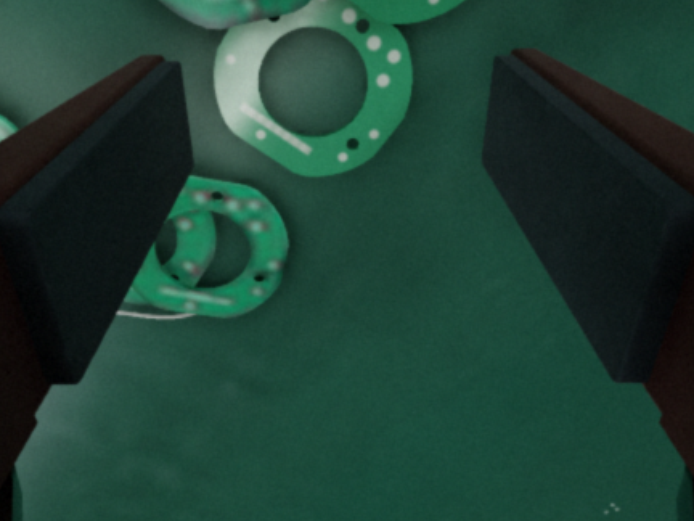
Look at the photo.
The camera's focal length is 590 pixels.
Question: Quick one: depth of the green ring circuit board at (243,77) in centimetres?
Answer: 12.9

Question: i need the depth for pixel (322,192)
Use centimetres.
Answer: 14.6

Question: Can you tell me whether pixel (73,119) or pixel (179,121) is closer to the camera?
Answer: pixel (73,119)

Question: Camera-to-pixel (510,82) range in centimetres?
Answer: 9.1

